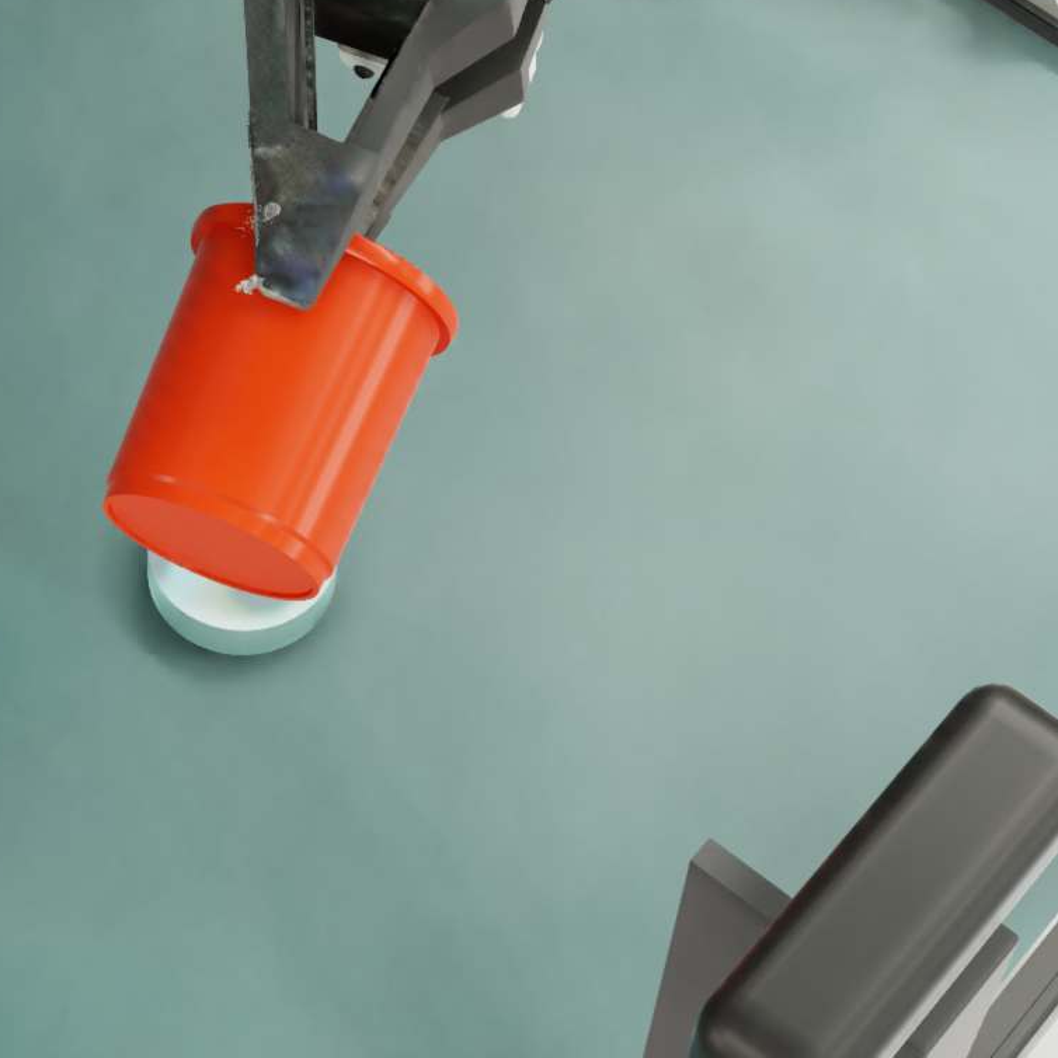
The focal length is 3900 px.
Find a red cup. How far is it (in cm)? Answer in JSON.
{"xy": [228, 467], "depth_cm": 82.0}
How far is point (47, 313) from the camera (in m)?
1.119
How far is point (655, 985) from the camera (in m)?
1.018
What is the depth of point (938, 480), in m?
1.104
